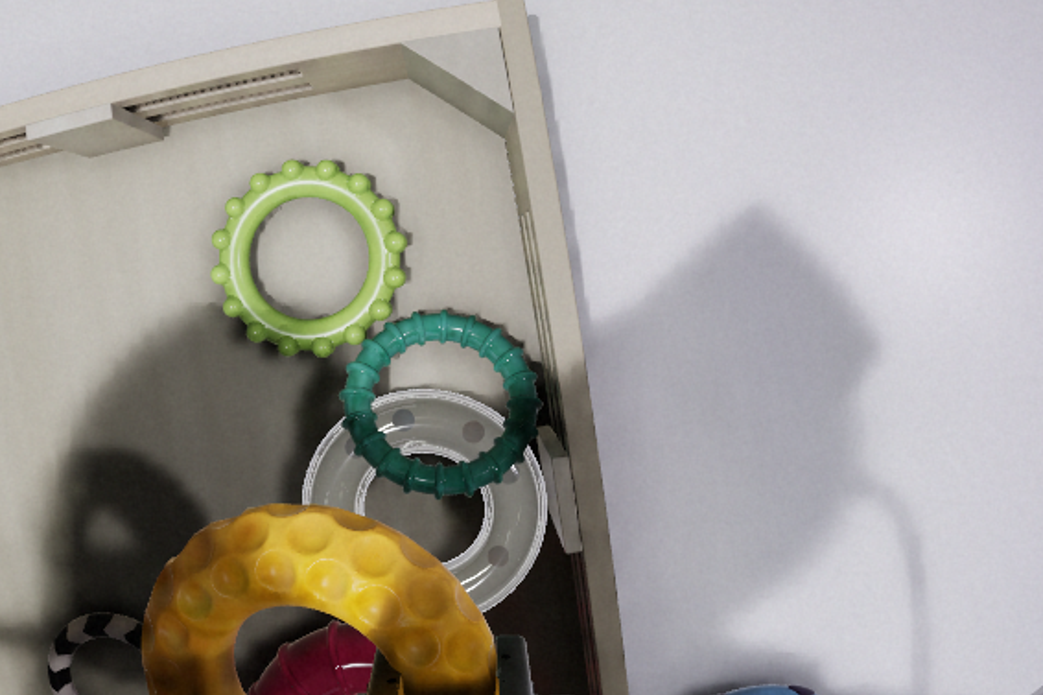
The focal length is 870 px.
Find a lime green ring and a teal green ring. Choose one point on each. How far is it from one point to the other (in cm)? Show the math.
Lime green ring: pixel (387, 264), depth ~ 28.5 cm
Teal green ring: pixel (513, 360), depth ~ 28.3 cm
Gap across the image ~ 5.2 cm
Depth gap = 28.5 - 28.3 = 0.2 cm
Straight-line distance = sqrt(gap across the image**2 + depth gap**2) = sqrt(5.2**2 + 0.2**2) = 5.2 cm
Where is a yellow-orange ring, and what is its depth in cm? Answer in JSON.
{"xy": [437, 642], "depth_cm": 16.9}
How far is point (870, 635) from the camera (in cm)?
31.1
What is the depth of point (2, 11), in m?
0.292
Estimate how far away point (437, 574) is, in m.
0.175
